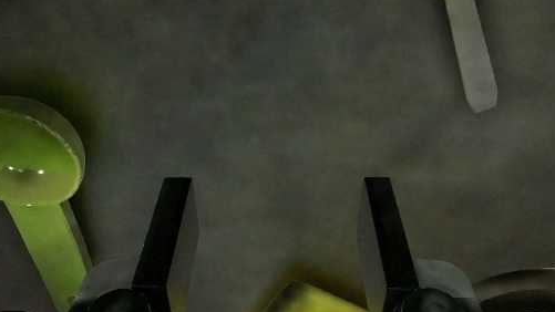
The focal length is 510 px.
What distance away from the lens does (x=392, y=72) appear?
0.533 feet

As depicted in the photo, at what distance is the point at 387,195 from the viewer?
0.415 feet

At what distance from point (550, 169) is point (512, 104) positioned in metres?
0.032

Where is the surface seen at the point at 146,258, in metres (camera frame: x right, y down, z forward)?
(-0.028, 0.022, 0.109)

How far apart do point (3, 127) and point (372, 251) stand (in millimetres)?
131

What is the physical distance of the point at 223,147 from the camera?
0.587ft

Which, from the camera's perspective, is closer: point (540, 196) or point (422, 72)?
point (422, 72)

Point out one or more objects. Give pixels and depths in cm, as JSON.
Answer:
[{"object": "teaspoon", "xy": [480, 69], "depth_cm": 15.6}]

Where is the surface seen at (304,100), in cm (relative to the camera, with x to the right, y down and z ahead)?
(0.9, -1.8, 16.8)

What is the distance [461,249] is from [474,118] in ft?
0.192

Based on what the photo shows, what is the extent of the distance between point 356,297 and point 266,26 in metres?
0.123

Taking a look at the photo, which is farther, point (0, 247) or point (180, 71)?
point (0, 247)

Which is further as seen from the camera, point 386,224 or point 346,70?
point 346,70

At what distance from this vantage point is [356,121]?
6.77 inches

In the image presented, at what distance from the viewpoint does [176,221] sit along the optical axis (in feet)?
0.388

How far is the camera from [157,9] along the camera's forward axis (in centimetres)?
15.4

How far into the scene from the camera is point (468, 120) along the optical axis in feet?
0.560

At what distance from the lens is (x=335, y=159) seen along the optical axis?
0.592 feet
